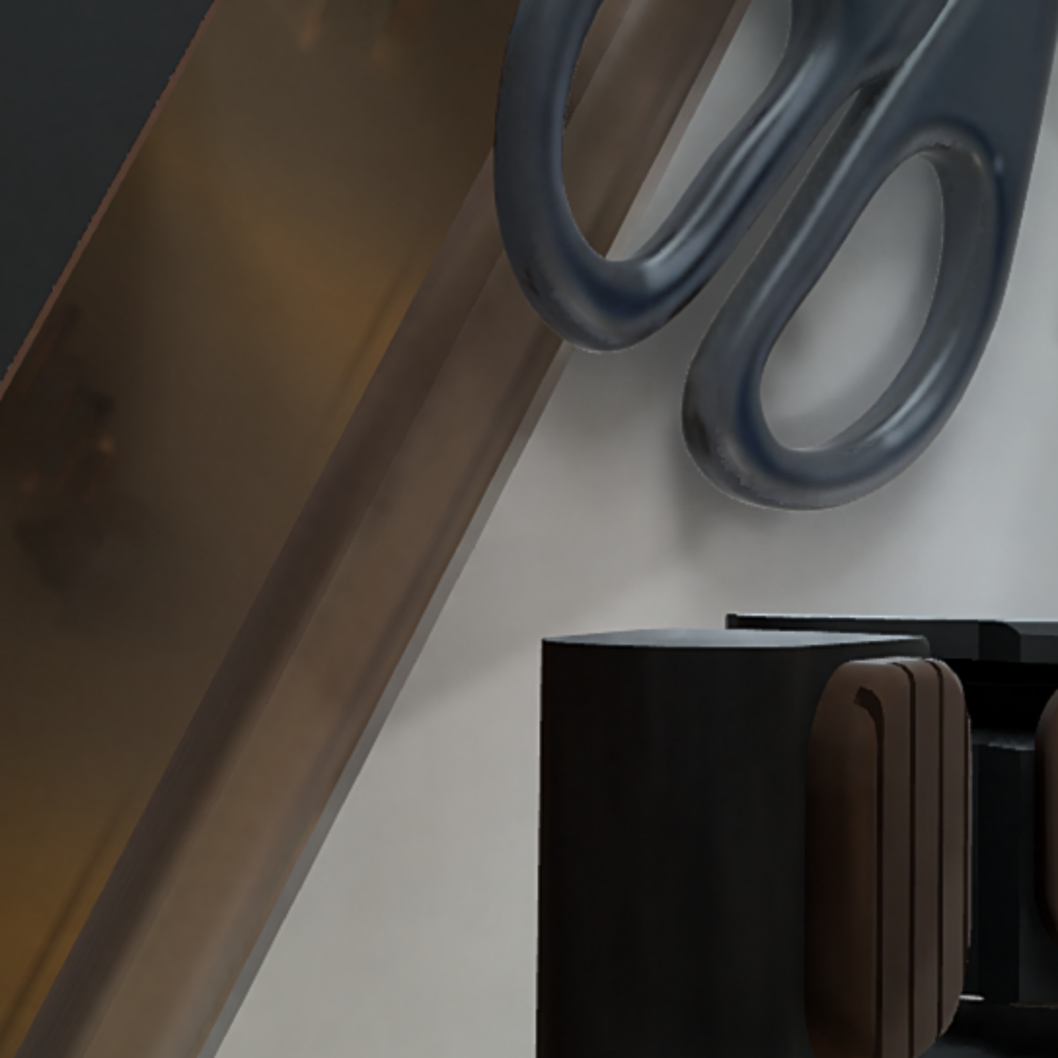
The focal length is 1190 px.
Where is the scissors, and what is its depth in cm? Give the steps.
Pixel: (982, 63)
Opposite edges: (779, 64), (779, 510)
Size in pixels = 510 - 64 = 446 px
Physical size ≈ 4.3 cm
Depth = focal length · physical size / size in pixels = 1190 · 4.3 / 446 = 11.5 cm
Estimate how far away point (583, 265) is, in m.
0.105
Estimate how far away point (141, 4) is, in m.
0.496
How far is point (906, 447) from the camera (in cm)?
12.6
